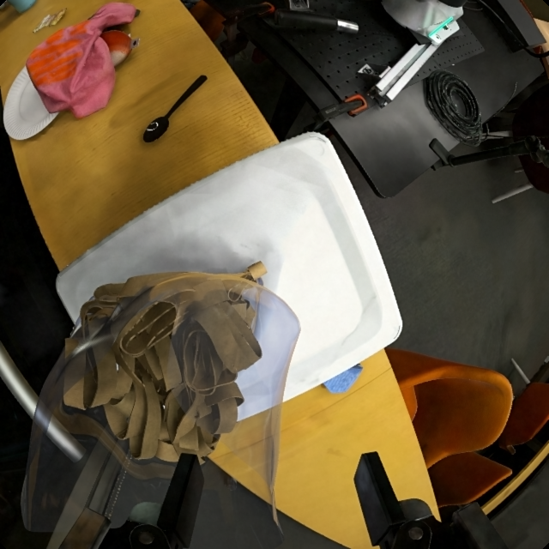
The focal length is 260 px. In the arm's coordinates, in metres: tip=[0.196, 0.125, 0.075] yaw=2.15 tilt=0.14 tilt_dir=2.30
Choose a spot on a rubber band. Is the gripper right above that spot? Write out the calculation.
Rubber band: at (139, 443)
Going straight down, the gripper lands at: (274, 433)
Error right in the image ≈ -0.085 m
Error up in the image ≈ -0.031 m
Image right, in the arm's axes = (cos(yaw), sin(yaw)) = (cos(2.15), sin(2.15)) = (-0.547, 0.837)
Image up, in the arm's axes = (-sin(yaw), cos(yaw)) = (-0.837, -0.547)
Move = error right · image right + error up · image up = -0.085 · (-0.547, 0.837) + (-0.031) · (-0.837, -0.547) = (0.072, -0.054) m
Target = tip + move = (0.196, 0.125) + (0.072, -0.054) = (0.268, 0.071) m
Distance to move = √(0.072² + (-0.054)²) = 0.090 m
Lined up (within 0.02 m)? 0.090 ≥ 0.02, so no
